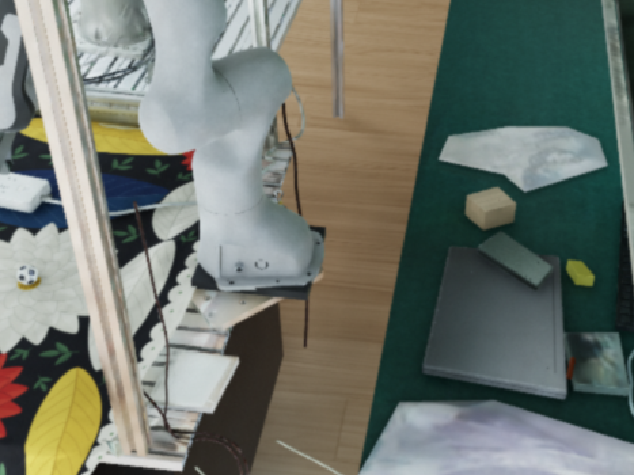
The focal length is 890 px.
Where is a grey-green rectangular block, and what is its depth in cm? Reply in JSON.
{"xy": [513, 255], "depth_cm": 162.4}
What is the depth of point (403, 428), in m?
1.355
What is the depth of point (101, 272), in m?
1.051
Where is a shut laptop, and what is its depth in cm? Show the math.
Pixel: (482, 303)
Opposite edges: (435, 304), (563, 328)
Apparent size = √((563 - 435)² + (328 - 304)²) = 130 px
Physical size ≈ 22.2 cm
Depth = focal length · physical size / apparent size = 890 · 22.2 / 130 = 152.0 cm
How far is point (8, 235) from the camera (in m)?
1.649
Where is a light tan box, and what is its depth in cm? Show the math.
Pixel: (481, 204)
Opposite edges: (465, 215), (514, 201)
Apparent size = √((514 - 465)² + (215 - 201)²) = 51 px
Physical size ≈ 10.1 cm
Depth = focal length · physical size / apparent size = 890 · 10.1 / 51 = 176.3 cm
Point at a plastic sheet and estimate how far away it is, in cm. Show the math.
Pixel: (483, 148)
Opposite edges: (438, 157), (606, 161)
Apparent size = √((606 - 438)² + (161 - 157)²) = 168 px
Physical size ≈ 36.0 cm
Depth = focal length · physical size / apparent size = 890 · 36.0 / 168 = 190.7 cm
